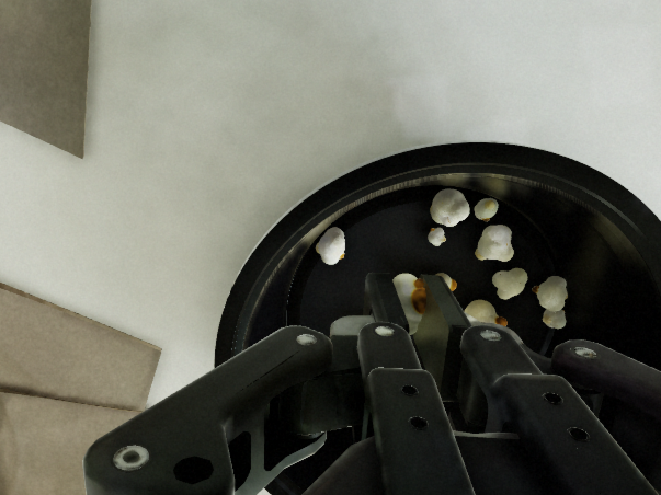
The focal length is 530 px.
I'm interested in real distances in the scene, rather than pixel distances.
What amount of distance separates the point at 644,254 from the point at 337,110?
0.412ft

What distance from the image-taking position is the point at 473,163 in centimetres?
18.0

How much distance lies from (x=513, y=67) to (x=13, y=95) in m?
0.209

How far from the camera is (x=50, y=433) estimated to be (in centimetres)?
27.0

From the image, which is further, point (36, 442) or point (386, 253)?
point (36, 442)

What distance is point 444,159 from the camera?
0.178 metres

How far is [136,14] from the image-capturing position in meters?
0.208

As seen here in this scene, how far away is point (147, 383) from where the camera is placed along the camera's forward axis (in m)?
0.264

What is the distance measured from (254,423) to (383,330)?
0.125 feet

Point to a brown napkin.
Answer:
(26, 326)

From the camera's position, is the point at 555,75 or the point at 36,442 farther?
the point at 36,442

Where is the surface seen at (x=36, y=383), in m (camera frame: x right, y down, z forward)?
(-0.154, 0.071, 0.261)

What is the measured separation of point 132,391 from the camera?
10.46 inches

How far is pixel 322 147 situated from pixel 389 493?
0.175m

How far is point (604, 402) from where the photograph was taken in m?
0.126

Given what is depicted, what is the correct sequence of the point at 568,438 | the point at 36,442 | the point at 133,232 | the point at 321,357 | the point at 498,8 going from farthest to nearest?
the point at 36,442, the point at 133,232, the point at 498,8, the point at 321,357, the point at 568,438

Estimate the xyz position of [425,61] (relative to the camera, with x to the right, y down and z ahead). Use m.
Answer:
(0.038, -0.075, 0.221)

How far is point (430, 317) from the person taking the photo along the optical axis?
152 mm
